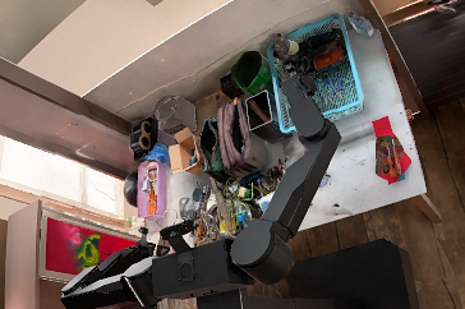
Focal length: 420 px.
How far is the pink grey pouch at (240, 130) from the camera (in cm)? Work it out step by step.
Real size ≈ 29.6 cm
Edges: (234, 99), (249, 174)
Size in pixels = sqrt((249 - 234)^2 + (174 - 99)^2) = 76 px
Depth = focal length * real size / size in pixels = 420 * 29.6 / 76 = 163.6 cm
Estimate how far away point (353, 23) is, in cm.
152.3
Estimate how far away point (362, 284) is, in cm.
193.7
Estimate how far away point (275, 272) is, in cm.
98.4
